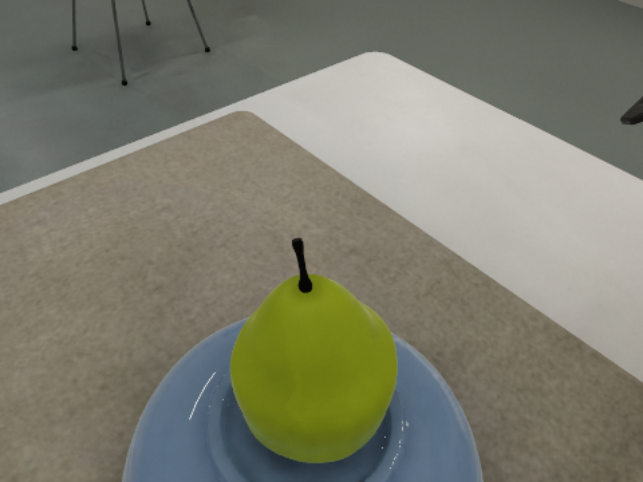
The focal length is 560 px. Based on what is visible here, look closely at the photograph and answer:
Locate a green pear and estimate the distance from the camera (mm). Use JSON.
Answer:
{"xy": [296, 367], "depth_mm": 201}

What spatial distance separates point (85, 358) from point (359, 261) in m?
0.212

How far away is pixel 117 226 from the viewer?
0.460 metres

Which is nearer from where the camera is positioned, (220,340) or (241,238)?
(220,340)

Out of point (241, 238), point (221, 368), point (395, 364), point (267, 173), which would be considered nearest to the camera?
point (395, 364)

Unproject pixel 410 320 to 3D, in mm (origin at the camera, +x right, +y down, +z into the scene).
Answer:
(64, 57, 402)

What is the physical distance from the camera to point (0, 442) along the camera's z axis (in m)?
0.323

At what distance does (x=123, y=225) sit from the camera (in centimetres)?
46.2

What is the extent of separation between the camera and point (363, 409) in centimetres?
20.6

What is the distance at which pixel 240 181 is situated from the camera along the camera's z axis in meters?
0.510

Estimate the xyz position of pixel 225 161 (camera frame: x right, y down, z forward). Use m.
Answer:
(-0.092, -0.077, 0.532)

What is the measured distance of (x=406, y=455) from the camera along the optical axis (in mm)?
245

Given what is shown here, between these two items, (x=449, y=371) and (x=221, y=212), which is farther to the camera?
(x=221, y=212)

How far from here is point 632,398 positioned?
364mm

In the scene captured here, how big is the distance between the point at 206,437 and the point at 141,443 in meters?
0.038

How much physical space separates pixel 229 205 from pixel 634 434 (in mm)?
341

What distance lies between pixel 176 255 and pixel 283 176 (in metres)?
0.133

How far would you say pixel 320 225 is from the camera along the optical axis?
0.471 m
